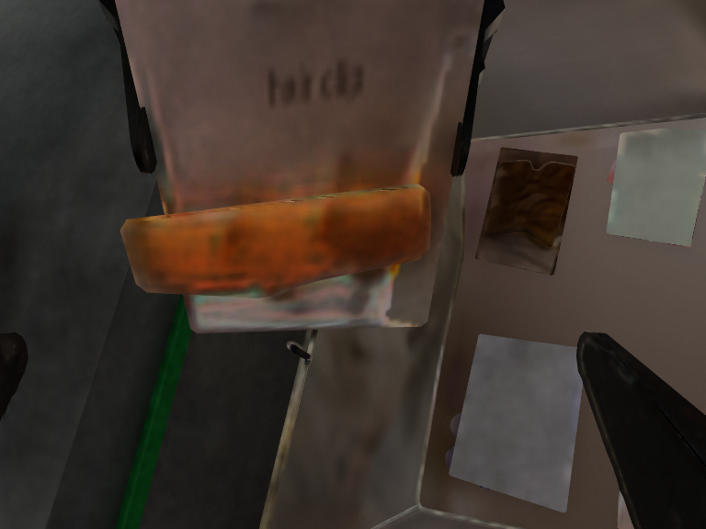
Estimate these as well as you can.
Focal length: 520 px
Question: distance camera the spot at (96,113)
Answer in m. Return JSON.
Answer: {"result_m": 0.251}

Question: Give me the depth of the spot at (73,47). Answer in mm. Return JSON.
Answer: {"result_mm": 281}

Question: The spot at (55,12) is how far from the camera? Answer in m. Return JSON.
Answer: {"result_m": 0.305}

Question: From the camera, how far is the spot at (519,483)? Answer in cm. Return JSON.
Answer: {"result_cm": 33.9}

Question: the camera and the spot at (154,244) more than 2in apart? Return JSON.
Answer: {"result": true}

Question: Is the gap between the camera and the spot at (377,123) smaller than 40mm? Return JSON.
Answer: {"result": false}

